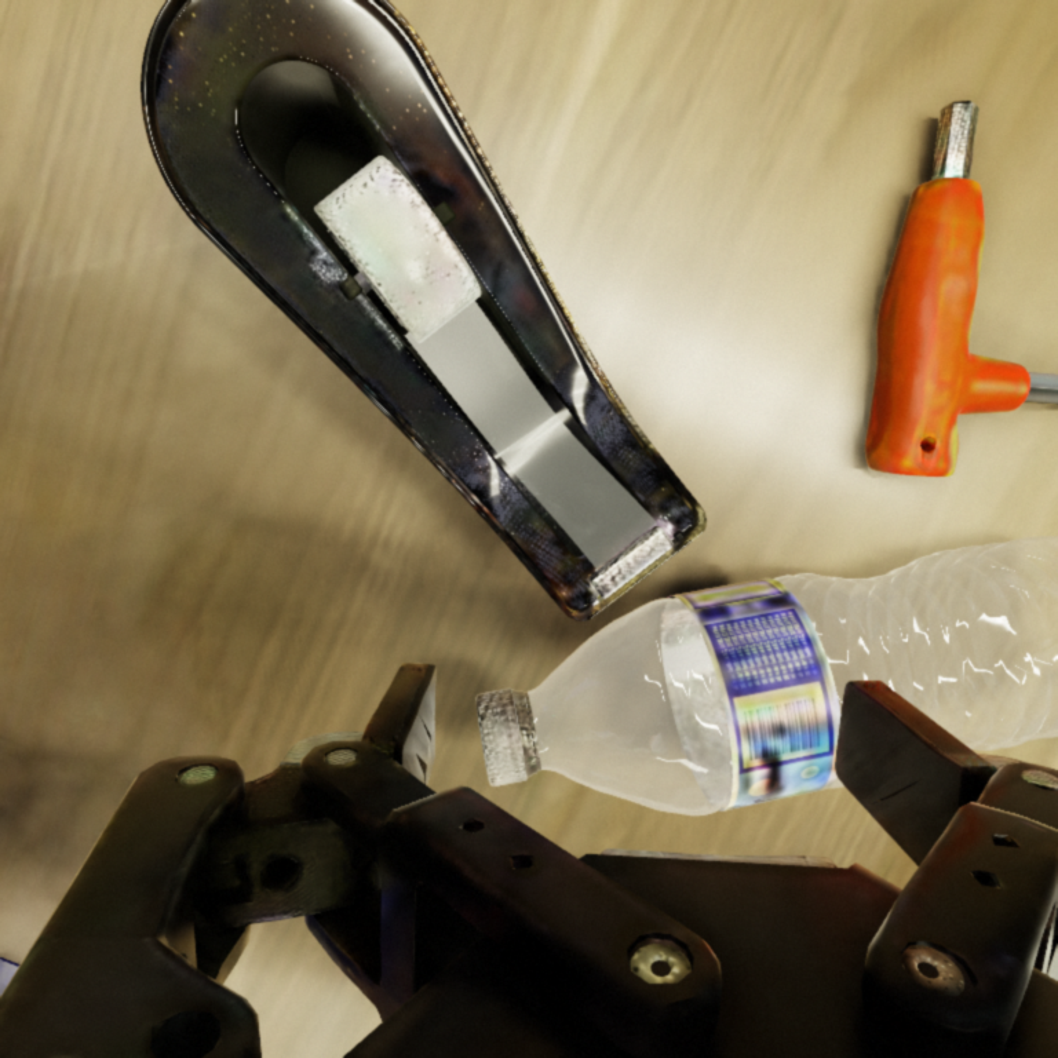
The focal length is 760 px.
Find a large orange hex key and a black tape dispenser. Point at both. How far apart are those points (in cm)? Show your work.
Large orange hex key: at (926, 433), depth ≈ 23.9 cm
Black tape dispenser: at (458, 316), depth ≈ 18.9 cm
Gap across the image ≈ 14.5 cm
Depth gap = 23.9 − 18.9 = 5.0 cm
Distance = √(gap across the image² + depth gap²) = √(14.5² + 5.0²) = 15.3 cm
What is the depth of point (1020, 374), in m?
0.24
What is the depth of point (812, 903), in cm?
8.7
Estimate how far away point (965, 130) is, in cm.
22.9
